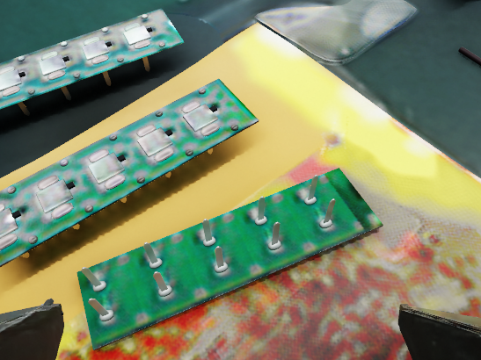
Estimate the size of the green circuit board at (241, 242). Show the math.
Real size: about 15.1 cm
Endpoints: (84, 310), (358, 192)
Size in pixels = sqrt((358 - 84)^2 + (310 - 192)^2) = 298 px
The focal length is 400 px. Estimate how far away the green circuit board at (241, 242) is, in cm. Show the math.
Depth = focal length * real size / size in pixels = 400 * 15.1 / 298 = 20.3 cm
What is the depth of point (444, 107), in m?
0.256
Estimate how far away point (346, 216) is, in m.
0.209
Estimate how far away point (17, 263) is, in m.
0.216
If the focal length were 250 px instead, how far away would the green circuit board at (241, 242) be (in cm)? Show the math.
Depth = focal length * real size / size in pixels = 250 * 15.1 / 298 = 12.7 cm
